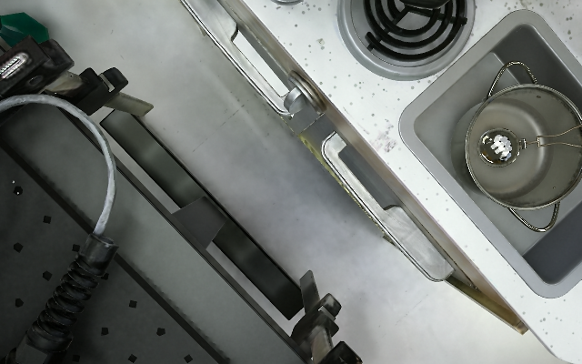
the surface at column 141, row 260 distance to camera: 29.8cm
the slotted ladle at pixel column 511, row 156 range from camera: 50.3cm
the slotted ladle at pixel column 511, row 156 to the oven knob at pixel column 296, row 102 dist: 25.0cm
